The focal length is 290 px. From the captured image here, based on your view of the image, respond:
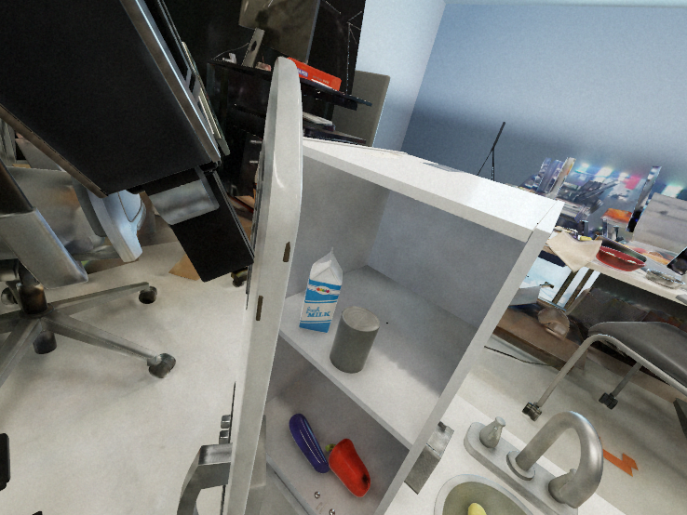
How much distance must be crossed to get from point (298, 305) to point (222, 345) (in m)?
0.816

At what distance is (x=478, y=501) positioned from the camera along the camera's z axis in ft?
1.363

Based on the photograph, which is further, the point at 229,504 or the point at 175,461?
the point at 175,461

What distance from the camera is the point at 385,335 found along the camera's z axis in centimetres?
40.7

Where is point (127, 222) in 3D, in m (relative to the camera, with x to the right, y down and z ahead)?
(-0.509, -0.083, 0.692)

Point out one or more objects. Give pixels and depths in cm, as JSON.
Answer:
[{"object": "tap knob", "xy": [491, 431], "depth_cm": 43.8}, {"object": "gray cylinder", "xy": [365, 327], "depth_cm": 31.0}, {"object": "purple eggplant", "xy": [307, 439], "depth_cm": 46.2}, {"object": "red pepper", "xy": [350, 474], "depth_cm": 41.8}, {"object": "fridge door", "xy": [234, 469], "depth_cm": 13.4}, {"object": "milk carton", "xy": [320, 274], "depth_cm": 34.0}]

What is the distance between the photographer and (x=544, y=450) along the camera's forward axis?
1.318ft

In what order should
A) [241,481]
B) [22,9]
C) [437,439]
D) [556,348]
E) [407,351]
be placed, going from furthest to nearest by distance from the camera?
[556,348], [407,351], [437,439], [241,481], [22,9]

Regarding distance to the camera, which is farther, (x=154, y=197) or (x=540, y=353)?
(x=540, y=353)

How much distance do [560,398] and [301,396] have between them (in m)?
1.304

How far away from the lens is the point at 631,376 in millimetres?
1225

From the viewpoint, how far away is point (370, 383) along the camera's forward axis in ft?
1.068

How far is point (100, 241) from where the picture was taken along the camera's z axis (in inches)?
26.98

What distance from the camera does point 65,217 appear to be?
0.674m

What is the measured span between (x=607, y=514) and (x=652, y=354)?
0.690 meters

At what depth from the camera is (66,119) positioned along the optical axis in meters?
0.060

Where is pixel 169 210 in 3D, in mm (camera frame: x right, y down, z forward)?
(-54, -15, 92)

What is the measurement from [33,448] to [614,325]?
166.2cm
